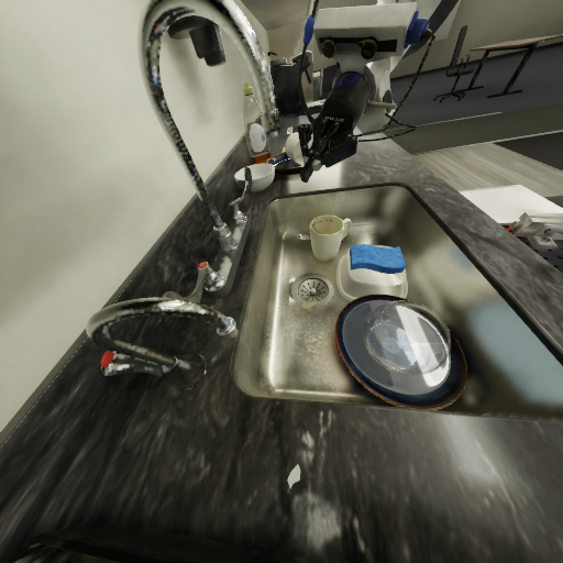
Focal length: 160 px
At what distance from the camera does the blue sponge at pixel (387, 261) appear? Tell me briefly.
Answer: Depth: 0.386 m.
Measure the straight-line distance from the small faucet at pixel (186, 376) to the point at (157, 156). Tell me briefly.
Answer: Around 0.347 m, point to point.
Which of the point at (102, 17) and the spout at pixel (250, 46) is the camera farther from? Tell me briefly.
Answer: The point at (102, 17) is further.
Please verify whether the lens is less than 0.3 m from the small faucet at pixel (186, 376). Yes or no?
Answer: Yes.
